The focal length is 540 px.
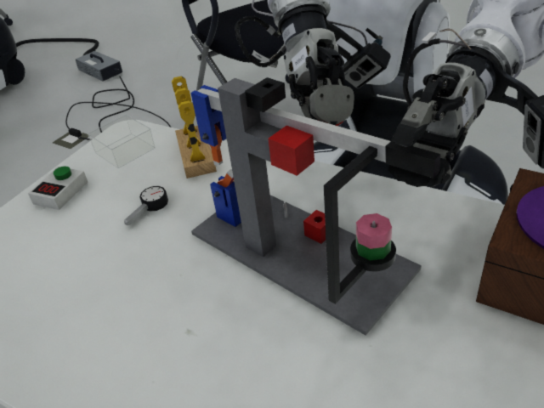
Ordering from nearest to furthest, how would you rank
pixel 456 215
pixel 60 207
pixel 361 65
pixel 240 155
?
pixel 240 155, pixel 361 65, pixel 456 215, pixel 60 207

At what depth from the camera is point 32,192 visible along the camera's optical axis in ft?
3.097

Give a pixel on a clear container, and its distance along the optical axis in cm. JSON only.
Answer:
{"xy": [116, 139], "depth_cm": 109.5}

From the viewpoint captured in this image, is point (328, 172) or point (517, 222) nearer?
point (517, 222)

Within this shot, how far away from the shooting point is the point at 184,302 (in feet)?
2.466

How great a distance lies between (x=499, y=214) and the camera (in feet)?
2.714

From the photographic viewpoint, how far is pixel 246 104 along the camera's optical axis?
0.636m

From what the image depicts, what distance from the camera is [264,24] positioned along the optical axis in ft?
2.457

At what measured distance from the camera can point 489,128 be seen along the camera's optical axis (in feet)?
7.397

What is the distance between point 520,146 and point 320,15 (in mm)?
1726

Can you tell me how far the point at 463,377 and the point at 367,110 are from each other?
884 millimetres

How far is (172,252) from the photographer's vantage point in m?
0.831

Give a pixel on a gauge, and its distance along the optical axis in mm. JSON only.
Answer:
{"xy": [151, 201], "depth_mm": 901}

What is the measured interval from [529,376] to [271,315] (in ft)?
1.041

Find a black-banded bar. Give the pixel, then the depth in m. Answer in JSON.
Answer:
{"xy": [189, 117], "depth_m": 0.920}

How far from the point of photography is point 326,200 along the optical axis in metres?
0.536

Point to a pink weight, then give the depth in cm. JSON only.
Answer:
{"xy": [377, 241], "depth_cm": 63.5}

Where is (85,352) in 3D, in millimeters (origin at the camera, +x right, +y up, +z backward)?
(-244, -194, -702)

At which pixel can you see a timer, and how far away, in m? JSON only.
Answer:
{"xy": [57, 192], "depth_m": 0.937}

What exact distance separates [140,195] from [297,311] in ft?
1.185

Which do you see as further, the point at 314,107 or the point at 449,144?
the point at 314,107

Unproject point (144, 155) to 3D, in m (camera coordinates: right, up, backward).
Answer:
(-0.250, 0.094, -1.049)

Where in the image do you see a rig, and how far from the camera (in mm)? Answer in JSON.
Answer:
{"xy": [296, 257], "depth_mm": 782}
